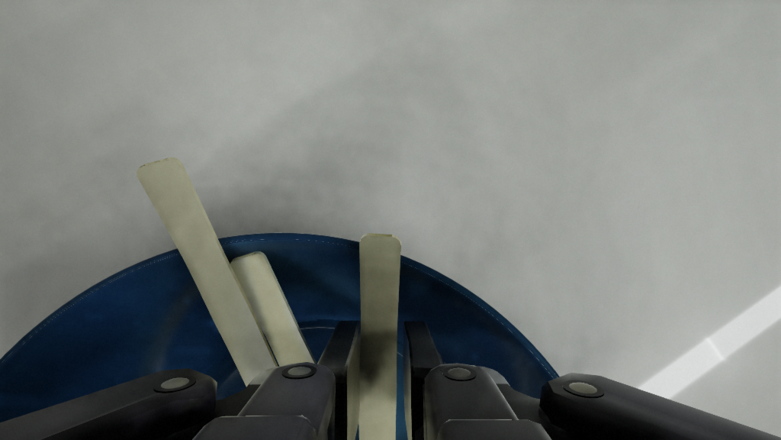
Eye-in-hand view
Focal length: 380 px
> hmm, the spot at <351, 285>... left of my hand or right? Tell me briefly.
For the spot at <351, 285>, it's left.
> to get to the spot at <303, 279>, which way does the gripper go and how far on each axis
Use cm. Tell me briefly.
2.5 centimeters left, 2.0 centimeters up and 0.8 centimeters forward to reach the spot at <303, 279>.
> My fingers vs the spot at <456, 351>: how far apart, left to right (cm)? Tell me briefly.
Best guess: 2.3 centimeters right.
